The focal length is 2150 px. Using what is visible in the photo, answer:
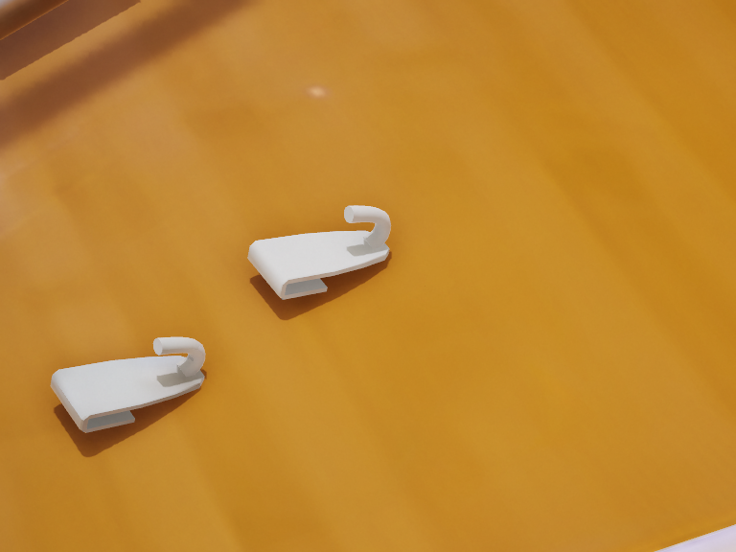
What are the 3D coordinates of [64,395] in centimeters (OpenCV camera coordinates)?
(-7.2, 2.8, 50.9)

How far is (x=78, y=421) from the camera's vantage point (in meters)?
0.505

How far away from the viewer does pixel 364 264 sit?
0.550 meters

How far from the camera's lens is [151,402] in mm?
514

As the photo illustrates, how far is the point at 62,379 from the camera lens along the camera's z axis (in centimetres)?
51.2

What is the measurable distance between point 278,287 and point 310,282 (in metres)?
0.012

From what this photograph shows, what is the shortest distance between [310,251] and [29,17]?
0.121m

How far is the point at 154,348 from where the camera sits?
516 millimetres

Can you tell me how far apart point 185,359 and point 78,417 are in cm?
3.4

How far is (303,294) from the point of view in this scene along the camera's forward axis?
543 millimetres

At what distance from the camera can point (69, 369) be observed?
1.688 ft

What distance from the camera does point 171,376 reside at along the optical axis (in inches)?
20.59

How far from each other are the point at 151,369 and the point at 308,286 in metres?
0.048

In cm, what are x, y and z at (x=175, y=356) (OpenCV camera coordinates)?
(-4.7, 2.0, 53.0)

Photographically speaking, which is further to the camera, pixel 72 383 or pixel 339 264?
pixel 339 264

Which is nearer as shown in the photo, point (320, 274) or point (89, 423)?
point (89, 423)

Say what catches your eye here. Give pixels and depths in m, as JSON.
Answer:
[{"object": "white plastic clip", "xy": [305, 252], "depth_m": 0.547}]
